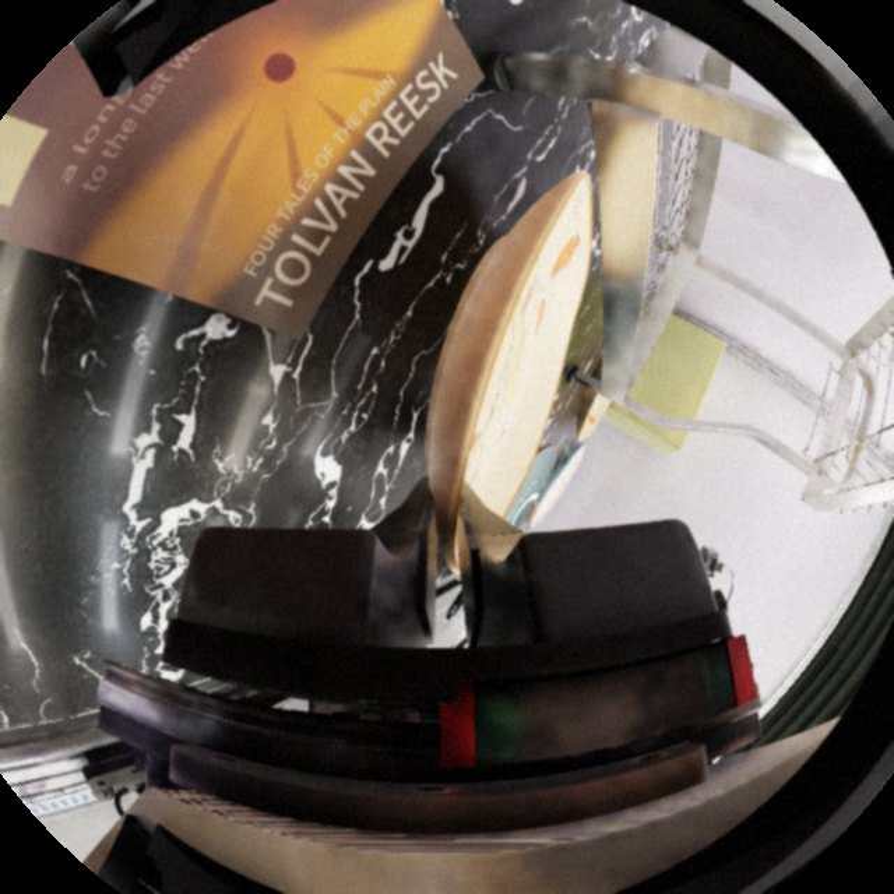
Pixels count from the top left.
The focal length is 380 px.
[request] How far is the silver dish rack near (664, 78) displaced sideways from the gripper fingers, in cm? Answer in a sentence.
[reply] The left-right offset of the silver dish rack near (664, 78) with respect to the end effector is 8.3 cm to the right.
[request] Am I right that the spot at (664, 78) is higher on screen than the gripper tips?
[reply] Yes.
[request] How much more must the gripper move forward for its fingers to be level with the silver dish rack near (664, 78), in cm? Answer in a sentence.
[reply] In the gripper's forward direction, the gap from the tips to the silver dish rack near (664, 78) measures 6.5 cm.
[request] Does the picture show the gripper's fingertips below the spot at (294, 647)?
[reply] No.
